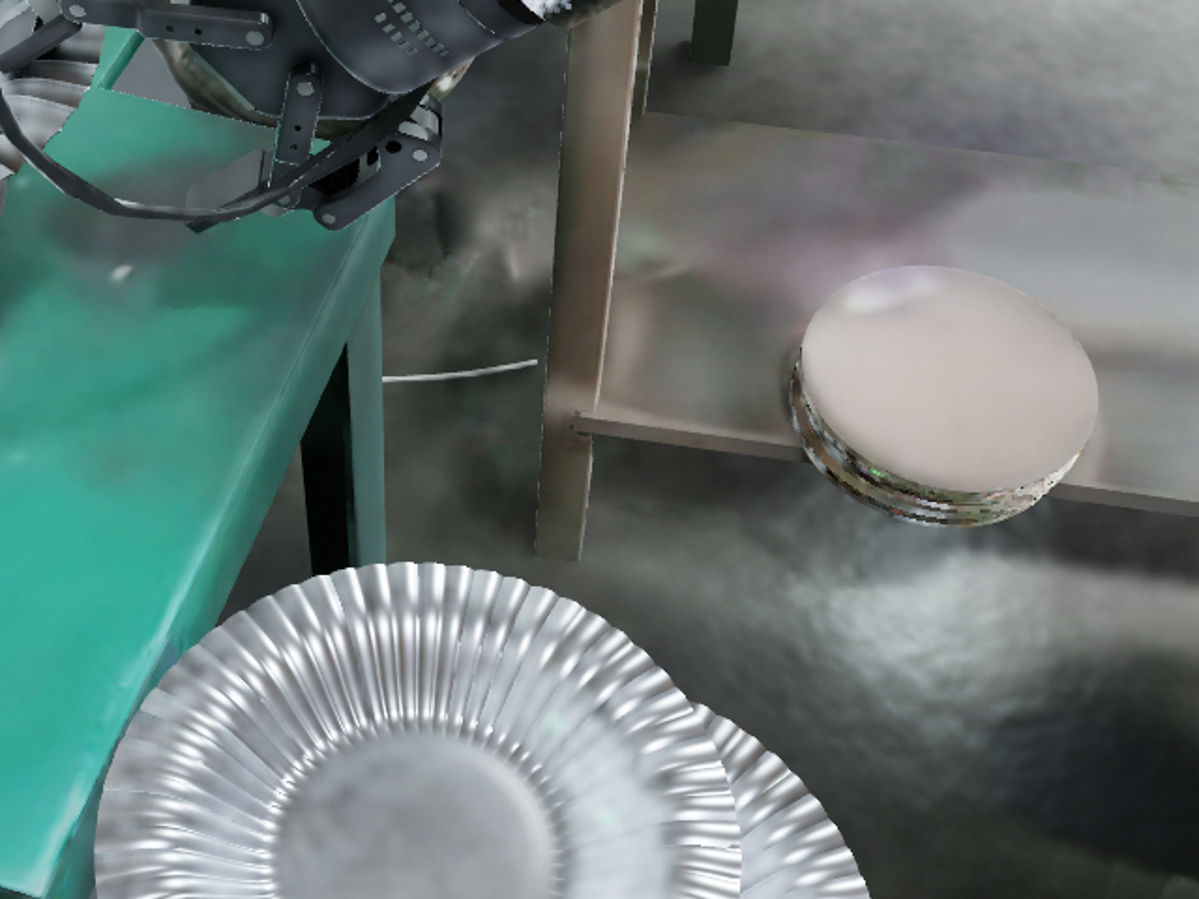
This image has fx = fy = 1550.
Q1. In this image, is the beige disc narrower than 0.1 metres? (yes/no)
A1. No

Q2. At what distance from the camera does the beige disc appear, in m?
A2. The depth is 1.24 metres.

